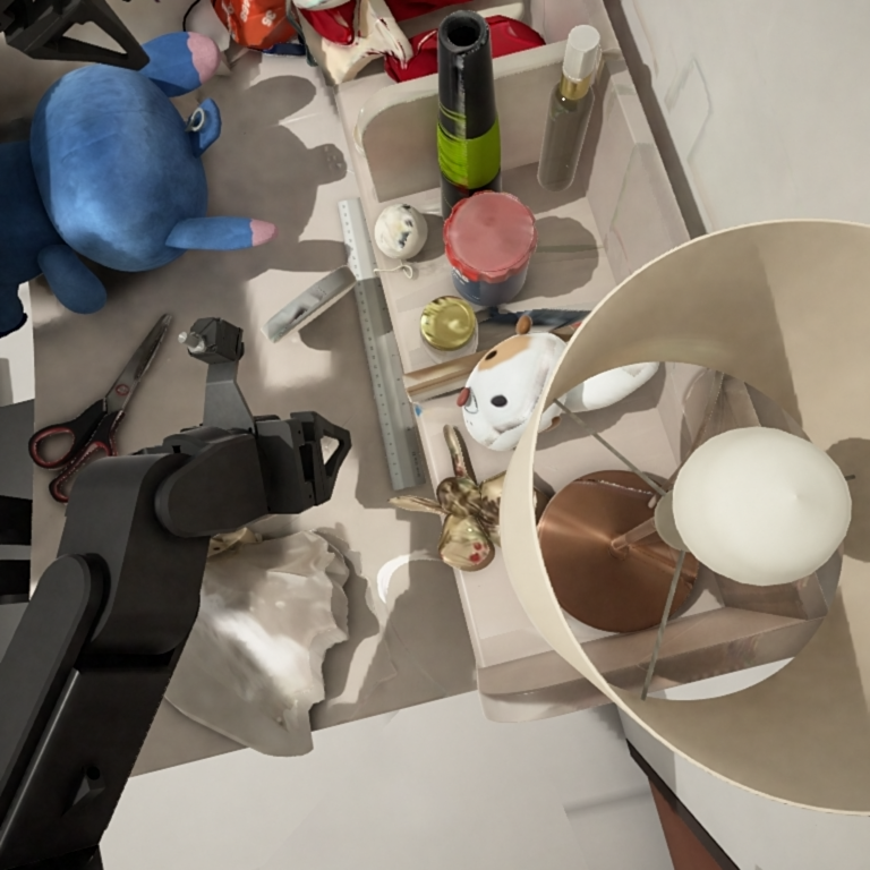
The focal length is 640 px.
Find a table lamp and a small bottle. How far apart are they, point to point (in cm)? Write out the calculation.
Table lamp: pixel (603, 569), depth ≈ 45.1 cm
Small bottle: pixel (555, 151), depth ≈ 48.3 cm
Offset in the image plane ≈ 30.8 cm
Depth offset = 48.3 − 45.1 = 3.2 cm
Distance = √(offset in the image plane² + depth offset²) = √(30.8² + 3.2²) = 31.0 cm
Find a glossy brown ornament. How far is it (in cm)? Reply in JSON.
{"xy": [463, 522], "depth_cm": 47.9}
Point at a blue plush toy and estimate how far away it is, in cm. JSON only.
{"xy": [133, 161], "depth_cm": 53.0}
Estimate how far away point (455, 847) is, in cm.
123.4
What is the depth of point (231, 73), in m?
0.717
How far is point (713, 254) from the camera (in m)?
0.212
